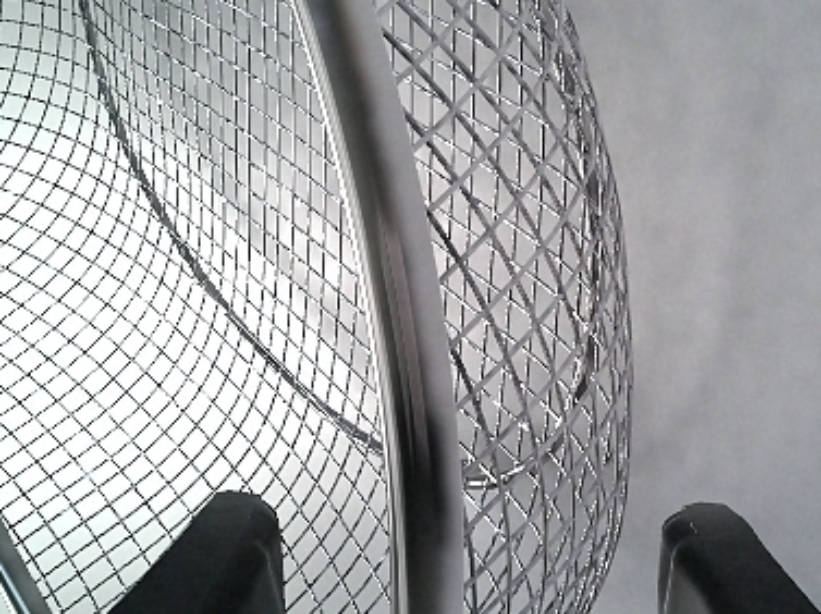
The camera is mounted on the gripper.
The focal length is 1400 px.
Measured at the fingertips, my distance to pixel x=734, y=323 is 7 centimetres.
